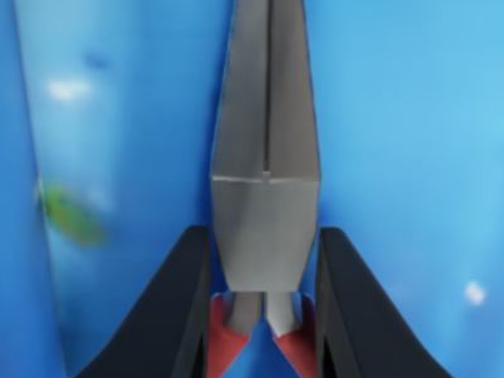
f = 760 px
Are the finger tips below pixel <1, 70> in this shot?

yes

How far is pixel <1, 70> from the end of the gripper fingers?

about 0.047 metres

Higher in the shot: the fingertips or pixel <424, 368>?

the fingertips

